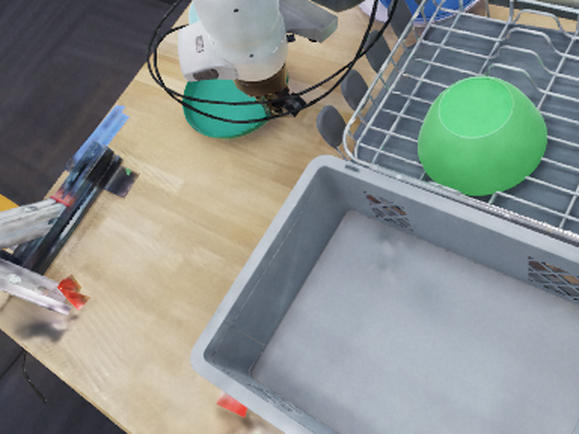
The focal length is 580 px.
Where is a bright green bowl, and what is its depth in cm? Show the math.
Location: (472, 121)
Opposite edges: (428, 110), (538, 165)
Span in the image = sqrt((538 - 428)^2 + (165 - 110)^2) = 123 px
Physical span: about 14.4 cm
Distance = focal length * physical span / span in the image = 580 * 14.4 / 123 = 67.9 cm
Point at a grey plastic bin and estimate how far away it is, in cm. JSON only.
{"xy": [435, 336], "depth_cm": 68.4}
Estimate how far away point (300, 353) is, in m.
0.73
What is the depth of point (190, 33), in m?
0.69
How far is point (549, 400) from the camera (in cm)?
61.8
